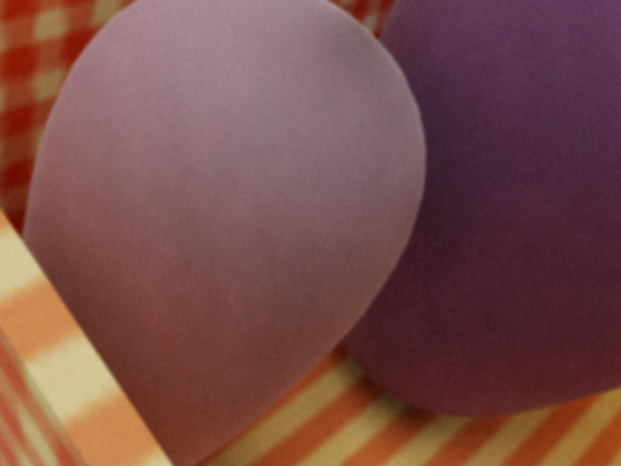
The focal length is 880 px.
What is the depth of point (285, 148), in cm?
8.3
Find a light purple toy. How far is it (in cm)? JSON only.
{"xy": [277, 109], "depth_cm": 8.3}
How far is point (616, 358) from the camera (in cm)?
13.0
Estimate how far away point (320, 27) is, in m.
0.090
